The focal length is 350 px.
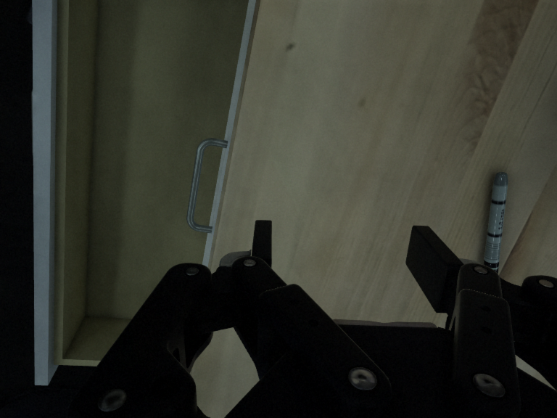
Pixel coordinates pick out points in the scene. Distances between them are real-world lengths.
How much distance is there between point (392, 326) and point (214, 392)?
0.989 feet

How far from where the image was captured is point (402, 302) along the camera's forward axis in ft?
1.11

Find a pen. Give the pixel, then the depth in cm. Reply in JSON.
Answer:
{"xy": [496, 223], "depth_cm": 30.8}

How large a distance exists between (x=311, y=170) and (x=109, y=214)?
0.42m

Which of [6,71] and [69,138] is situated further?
[6,71]

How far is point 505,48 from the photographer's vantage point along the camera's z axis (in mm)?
261

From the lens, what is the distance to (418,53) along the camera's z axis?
0.824ft

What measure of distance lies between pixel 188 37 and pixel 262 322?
1.615ft

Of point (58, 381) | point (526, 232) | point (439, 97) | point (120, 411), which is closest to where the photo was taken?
point (120, 411)

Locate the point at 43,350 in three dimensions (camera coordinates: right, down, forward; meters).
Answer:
(-0.342, 0.207, 0.510)

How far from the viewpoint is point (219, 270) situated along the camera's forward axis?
0.409 ft

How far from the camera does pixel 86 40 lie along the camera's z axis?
1.433ft

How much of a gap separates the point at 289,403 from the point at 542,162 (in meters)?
0.34

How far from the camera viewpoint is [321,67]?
0.24 metres

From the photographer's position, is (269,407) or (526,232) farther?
(526,232)

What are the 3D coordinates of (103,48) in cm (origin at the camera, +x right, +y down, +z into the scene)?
(-23.9, -21.9, 47.8)

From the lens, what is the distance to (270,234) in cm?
14.6

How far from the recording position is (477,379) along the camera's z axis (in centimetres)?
7.1
